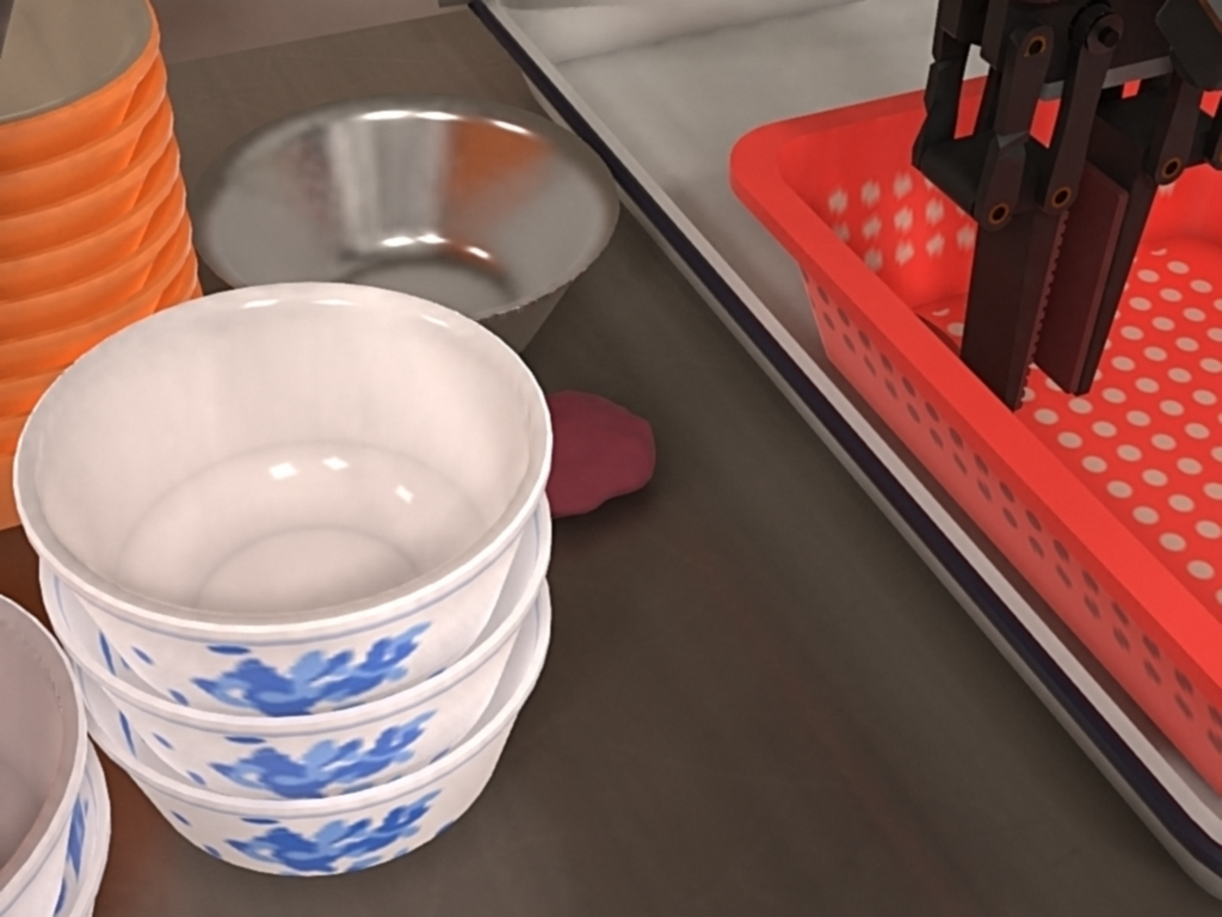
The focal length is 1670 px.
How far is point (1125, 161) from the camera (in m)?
0.449
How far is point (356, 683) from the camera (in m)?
0.338
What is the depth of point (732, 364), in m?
0.565
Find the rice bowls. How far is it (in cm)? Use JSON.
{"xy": [313, 542], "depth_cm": 40.5}
